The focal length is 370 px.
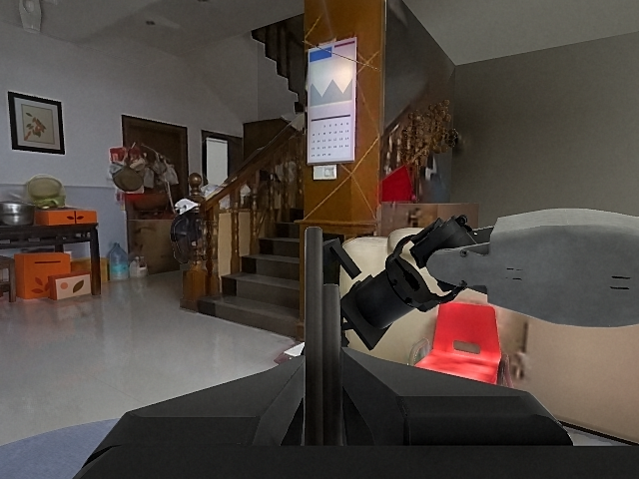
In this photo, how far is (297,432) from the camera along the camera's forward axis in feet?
0.33

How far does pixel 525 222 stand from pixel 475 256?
0.06 meters

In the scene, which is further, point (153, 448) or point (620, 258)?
point (620, 258)

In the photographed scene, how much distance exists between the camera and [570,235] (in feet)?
1.00

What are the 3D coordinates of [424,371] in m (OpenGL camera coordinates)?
(0.019, -0.024, -0.067)

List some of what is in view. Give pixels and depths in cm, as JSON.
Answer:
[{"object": "thin cylindrical rod", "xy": [317, 418], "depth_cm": 11.4}]

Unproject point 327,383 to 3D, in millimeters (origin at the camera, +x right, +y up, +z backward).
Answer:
(3, -45, -117)

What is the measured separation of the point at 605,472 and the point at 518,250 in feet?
1.05

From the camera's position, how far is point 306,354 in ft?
0.40

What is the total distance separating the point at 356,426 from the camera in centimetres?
9.9

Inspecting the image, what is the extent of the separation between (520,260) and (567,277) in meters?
0.04

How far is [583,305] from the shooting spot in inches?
12.30

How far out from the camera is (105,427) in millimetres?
660

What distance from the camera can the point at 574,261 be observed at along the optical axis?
0.31m

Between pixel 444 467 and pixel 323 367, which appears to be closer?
pixel 444 467

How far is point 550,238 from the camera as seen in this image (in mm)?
312

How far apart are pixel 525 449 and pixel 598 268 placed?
0.33m

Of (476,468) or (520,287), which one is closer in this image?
(476,468)
